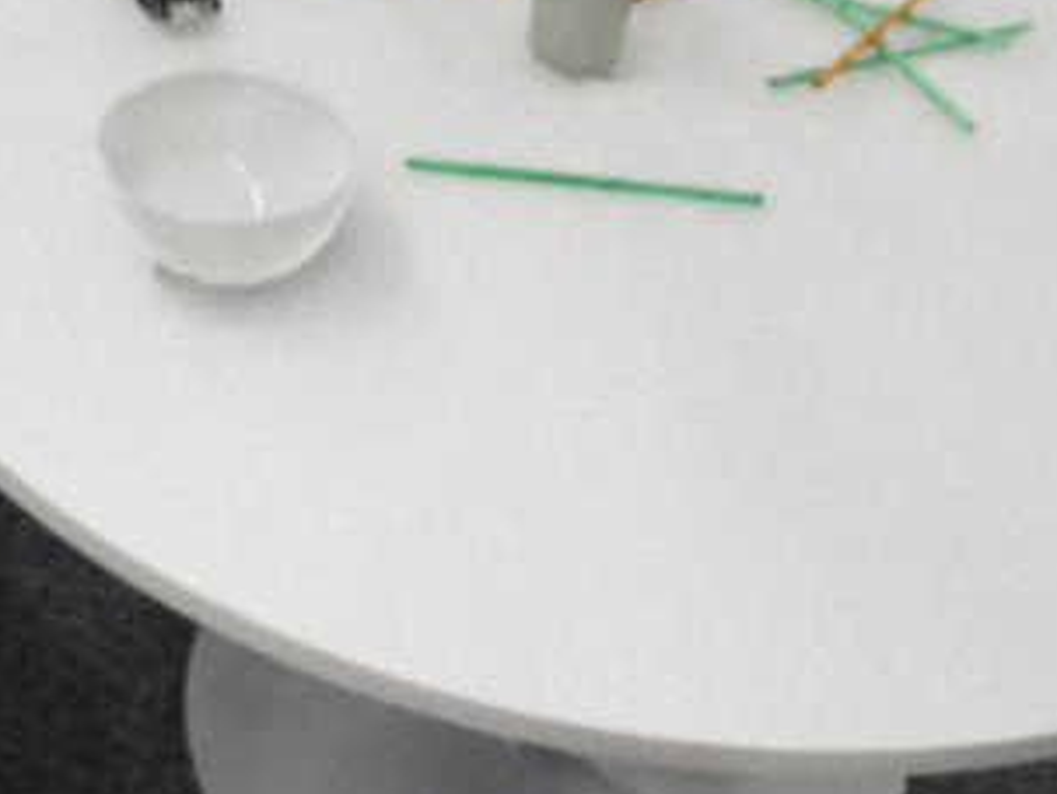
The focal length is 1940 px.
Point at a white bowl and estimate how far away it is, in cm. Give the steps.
Position in the image: (194, 187)
Edge pixels: (98, 176), (356, 176)
Apparent size = 356 - 98 = 258 px
Actual size: about 14.6 cm
Depth = focal length * actual size / apparent size = 1940 * 14.6 / 258 = 109.8 cm
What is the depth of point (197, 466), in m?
1.06
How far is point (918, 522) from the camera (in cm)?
112.3
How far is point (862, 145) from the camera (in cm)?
138.0
